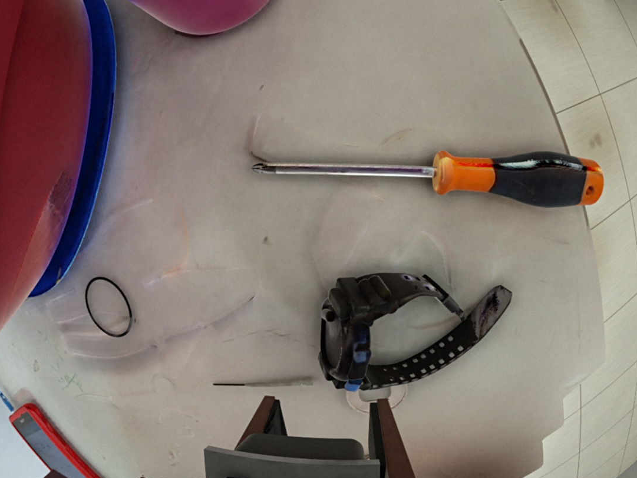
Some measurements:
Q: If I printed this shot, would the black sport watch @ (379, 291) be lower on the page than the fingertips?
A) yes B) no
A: B
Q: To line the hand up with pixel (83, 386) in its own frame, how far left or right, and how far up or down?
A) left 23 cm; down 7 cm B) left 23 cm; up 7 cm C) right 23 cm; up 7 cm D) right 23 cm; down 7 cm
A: A
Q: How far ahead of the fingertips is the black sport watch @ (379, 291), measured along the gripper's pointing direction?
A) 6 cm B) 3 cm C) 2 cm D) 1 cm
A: B
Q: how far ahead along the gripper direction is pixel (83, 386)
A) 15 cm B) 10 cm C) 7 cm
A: C
